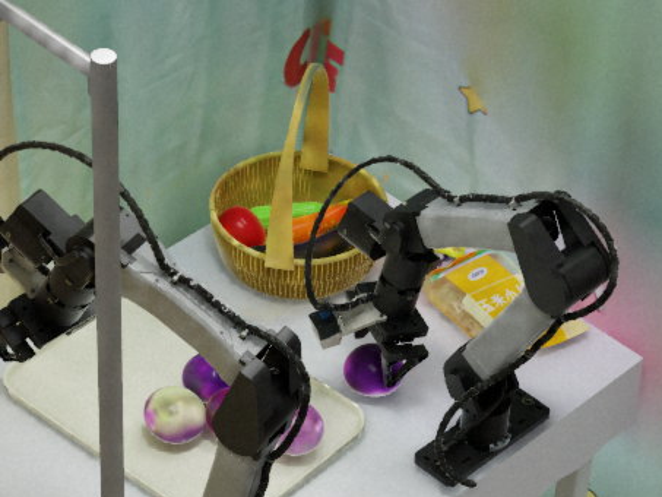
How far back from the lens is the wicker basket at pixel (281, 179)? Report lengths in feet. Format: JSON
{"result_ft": 11.5}
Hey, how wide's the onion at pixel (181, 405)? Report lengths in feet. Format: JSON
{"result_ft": 0.3}
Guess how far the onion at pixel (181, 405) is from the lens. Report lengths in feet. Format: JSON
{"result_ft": 11.1}
